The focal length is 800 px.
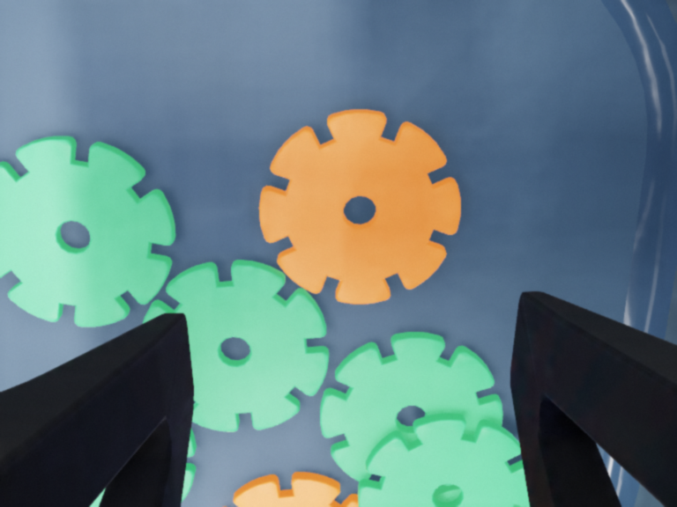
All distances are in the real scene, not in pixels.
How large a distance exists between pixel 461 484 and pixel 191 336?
56mm

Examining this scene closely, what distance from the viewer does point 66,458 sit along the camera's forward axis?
0.201 ft

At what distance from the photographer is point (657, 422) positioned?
61 millimetres

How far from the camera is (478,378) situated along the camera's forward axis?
0.14 meters

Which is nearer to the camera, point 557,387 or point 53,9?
point 557,387

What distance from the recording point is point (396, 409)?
144 millimetres

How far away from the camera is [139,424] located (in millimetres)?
80

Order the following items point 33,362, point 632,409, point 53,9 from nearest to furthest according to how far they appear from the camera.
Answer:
point 632,409
point 53,9
point 33,362

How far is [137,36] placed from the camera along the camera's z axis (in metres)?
0.12

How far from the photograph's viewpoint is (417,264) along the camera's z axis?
135 mm

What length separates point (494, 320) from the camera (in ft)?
0.46

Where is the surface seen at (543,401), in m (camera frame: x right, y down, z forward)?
(0.023, 0.017, 0.091)

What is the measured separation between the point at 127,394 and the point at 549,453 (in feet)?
0.15

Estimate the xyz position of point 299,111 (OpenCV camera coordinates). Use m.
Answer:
(-0.006, -0.023, 0.128)

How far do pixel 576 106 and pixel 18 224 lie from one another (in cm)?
9.2

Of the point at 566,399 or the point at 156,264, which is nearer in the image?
the point at 566,399

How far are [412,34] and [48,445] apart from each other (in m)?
0.09
